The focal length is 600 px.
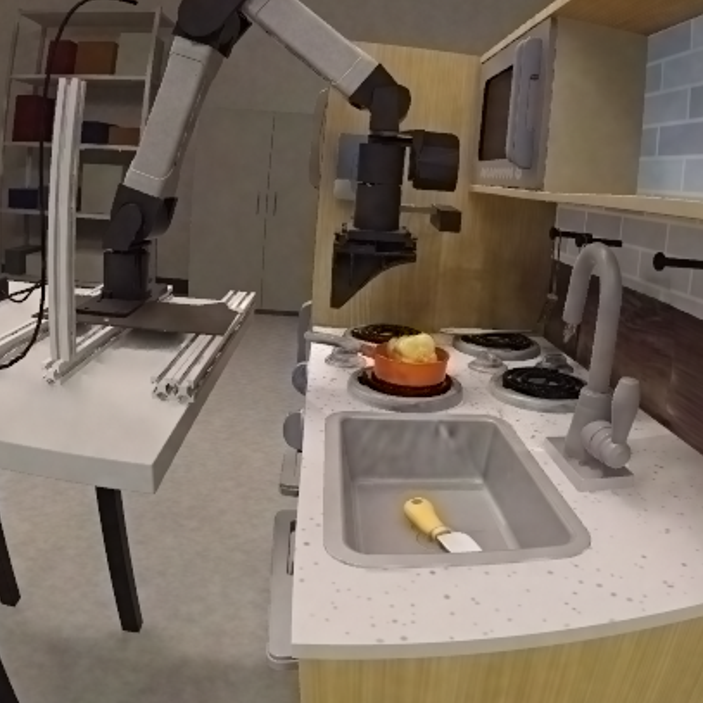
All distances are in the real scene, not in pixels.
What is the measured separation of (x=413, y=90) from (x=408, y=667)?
0.797 m

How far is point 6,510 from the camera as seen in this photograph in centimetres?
133.7

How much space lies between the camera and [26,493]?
1.433 meters

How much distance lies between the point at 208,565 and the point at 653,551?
43.33 inches

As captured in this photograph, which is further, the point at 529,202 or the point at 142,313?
the point at 529,202

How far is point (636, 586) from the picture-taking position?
1.098ft

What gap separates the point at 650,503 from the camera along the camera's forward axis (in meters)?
0.436

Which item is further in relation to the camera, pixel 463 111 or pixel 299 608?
pixel 463 111

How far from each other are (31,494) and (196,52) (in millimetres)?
1269

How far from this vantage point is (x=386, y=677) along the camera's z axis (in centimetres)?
30.6

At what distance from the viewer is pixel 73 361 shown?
551 mm

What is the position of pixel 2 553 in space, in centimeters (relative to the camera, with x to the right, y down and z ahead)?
(-68.1, 40.8, 99.8)

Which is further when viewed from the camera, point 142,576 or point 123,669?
point 142,576

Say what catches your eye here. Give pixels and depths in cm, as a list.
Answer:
- tap spout (572, 315): 54.3 cm
- microwave door (512, 156): 61.0 cm
- orange pot (380, 360): 65.8 cm

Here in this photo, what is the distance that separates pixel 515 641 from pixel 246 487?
139.6 cm

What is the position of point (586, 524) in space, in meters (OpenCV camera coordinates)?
(0.169, 0.134, 0.413)

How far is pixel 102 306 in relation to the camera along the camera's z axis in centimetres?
69.2

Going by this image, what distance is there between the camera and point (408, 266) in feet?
3.054
